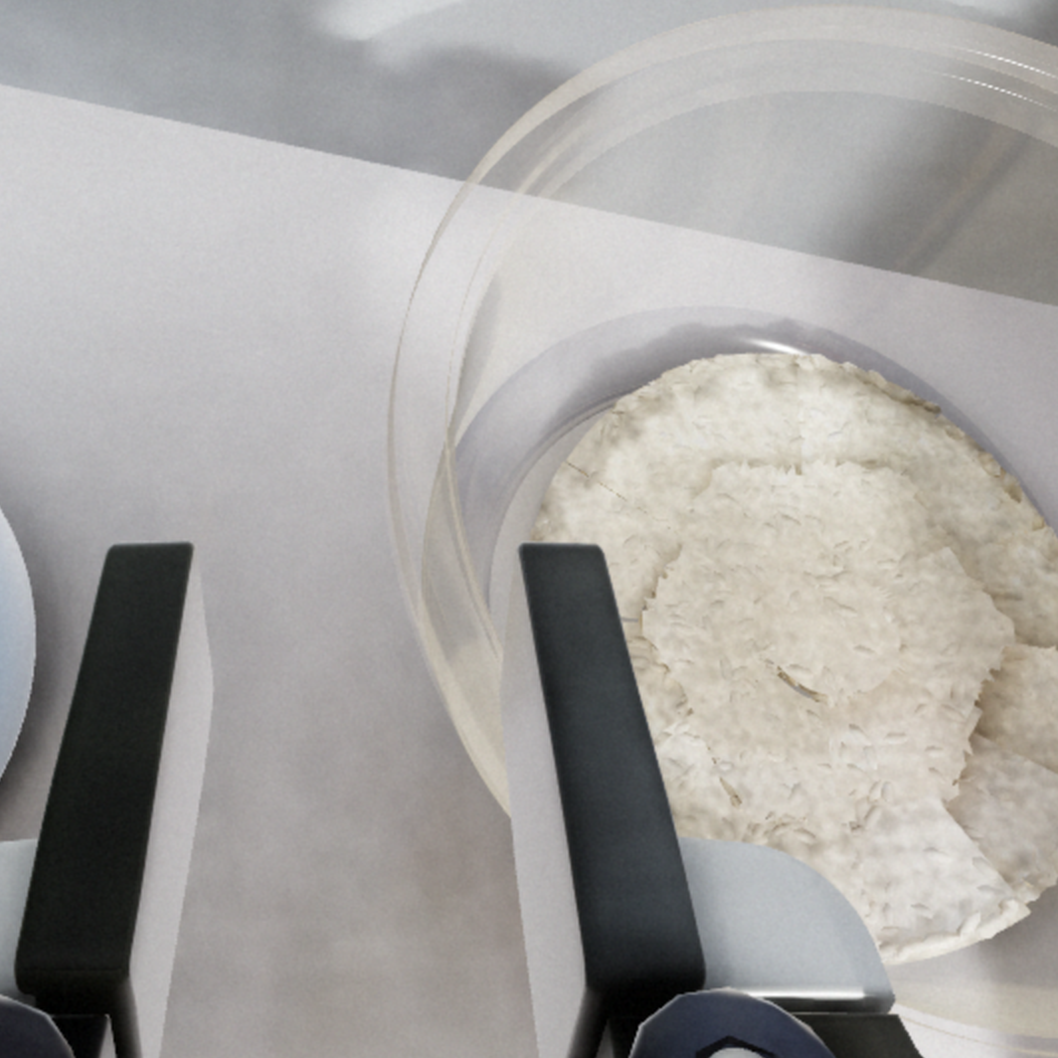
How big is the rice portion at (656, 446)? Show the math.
Physical size ≈ 2.2 cm
Edges: (604, 414), (711, 481)
Size in pixels = sqrt((711 - 604)^2 + (481 - 414)^2) = 126 px
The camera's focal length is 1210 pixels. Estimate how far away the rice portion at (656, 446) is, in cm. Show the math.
Distance = focal length * physical size / size in pixels = 1210 * 2.2 / 126 = 21.1 cm
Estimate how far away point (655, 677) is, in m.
0.198
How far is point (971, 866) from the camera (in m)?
0.184
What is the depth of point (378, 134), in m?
0.240
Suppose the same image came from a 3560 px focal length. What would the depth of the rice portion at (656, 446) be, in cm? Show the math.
Distance = focal length * physical size / size in pixels = 3560 * 2.2 / 126 = 62.2 cm
